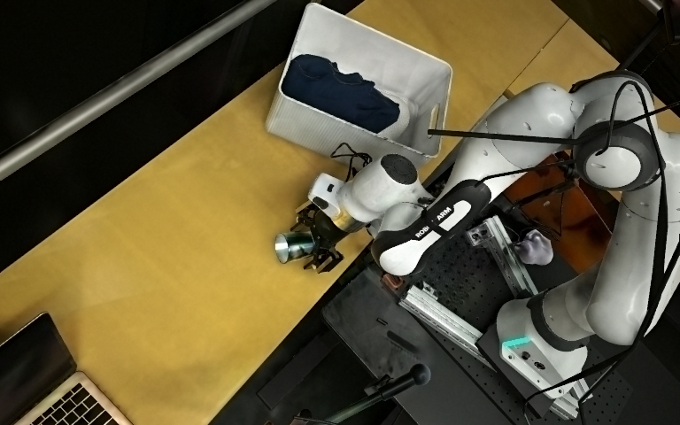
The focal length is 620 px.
Input: Taking the spot at pixel column 394, row 274 as the reference, how far behind it is the spot at pixel column 354, row 369 in depth, in m? Answer in JSON.
Output: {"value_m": 0.97}
Input: In this picture, how far from the camera is the white bag at column 537, row 249, in m? Answer in JSON.
Output: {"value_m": 1.49}
Input: hey which is further back, the spot at pixel column 269, row 344 or the spot at pixel column 512, row 86
Answer in JSON.
Output: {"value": "spot at pixel column 512, row 86"}
Input: How far into the scene is the spot at pixel column 164, row 390, counting from the camera, in m? Answer in JSON.
Output: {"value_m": 1.12}
